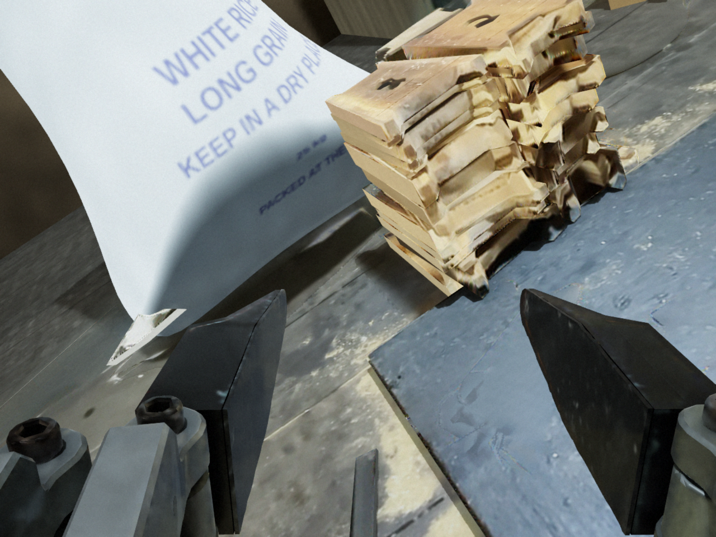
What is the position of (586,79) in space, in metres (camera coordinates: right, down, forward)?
(0.201, -0.166, 0.514)

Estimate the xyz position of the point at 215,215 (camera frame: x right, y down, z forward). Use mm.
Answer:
(-150, -56, 615)

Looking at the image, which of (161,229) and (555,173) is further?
(161,229)

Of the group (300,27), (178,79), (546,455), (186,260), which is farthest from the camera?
(300,27)

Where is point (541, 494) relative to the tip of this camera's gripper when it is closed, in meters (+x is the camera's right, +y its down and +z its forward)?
(0.110, 0.142, 0.250)

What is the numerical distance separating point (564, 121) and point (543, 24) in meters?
0.095

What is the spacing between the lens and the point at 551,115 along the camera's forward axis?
552mm

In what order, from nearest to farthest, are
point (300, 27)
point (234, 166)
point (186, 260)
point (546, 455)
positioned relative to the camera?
point (546, 455)
point (234, 166)
point (186, 260)
point (300, 27)

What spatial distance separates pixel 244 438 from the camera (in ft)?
0.283

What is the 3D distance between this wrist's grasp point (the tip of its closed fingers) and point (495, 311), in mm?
421

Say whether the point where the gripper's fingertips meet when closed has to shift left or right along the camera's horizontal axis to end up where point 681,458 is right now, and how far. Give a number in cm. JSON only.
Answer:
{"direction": "right", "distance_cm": 2.8}

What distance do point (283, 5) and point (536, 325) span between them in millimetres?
1923

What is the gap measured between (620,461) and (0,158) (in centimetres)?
200.4

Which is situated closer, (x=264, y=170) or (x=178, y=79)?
(x=178, y=79)

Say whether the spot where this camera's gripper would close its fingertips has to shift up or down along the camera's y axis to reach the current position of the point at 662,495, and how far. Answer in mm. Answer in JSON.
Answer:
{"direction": "down", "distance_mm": 24}

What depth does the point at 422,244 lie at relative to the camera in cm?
57.6

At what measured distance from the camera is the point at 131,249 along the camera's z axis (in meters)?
0.655

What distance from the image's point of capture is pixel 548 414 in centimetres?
42.9

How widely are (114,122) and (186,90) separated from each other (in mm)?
82

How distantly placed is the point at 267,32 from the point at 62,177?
55.34 inches

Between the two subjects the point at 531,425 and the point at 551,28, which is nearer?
the point at 531,425

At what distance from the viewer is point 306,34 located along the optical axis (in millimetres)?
1890

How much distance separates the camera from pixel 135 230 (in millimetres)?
623

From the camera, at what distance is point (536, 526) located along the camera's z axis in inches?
14.63

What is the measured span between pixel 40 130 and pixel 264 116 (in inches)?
56.71

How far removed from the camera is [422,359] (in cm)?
53.8

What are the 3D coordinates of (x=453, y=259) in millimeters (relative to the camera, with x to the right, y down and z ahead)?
(92, -9, 565)
